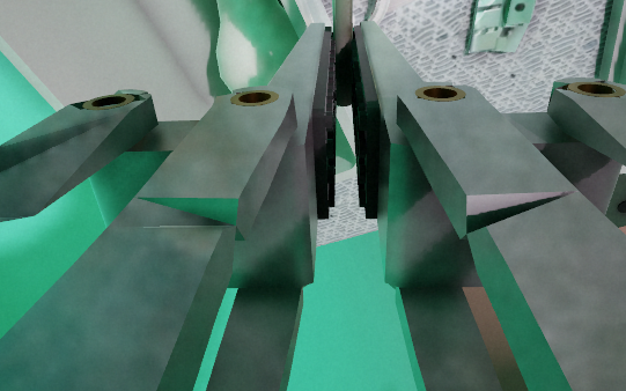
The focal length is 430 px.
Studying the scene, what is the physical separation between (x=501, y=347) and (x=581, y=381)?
5.972ft

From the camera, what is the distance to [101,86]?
19.1 centimetres

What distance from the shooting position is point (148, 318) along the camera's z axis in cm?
2.2

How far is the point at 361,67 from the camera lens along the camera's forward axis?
83 millimetres

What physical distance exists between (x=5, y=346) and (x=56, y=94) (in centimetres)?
17.7

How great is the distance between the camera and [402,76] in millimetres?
74

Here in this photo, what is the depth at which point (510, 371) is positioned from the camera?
169.3 centimetres

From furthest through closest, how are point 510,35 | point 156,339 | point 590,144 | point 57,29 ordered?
point 510,35
point 57,29
point 590,144
point 156,339

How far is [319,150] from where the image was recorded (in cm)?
6.7

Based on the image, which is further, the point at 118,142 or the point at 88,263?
the point at 118,142

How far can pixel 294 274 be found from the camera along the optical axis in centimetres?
6.1

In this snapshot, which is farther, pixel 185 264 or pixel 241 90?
pixel 241 90

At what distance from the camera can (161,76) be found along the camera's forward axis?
0.23 m

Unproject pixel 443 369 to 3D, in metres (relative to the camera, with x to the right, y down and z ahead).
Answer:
(0.015, 0.020, 0.050)

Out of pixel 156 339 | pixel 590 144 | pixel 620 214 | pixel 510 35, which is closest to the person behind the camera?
pixel 156 339

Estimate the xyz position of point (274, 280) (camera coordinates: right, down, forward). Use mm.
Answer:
(-5, 12, 61)

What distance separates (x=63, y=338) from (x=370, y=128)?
2.00 inches

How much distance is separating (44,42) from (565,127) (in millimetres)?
190

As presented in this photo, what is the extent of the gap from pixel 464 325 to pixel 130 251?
44mm

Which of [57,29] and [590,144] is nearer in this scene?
[590,144]

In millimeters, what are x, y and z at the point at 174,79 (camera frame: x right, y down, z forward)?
(-77, -65, 239)

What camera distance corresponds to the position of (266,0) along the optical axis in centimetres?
19.4

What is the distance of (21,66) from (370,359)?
416 mm
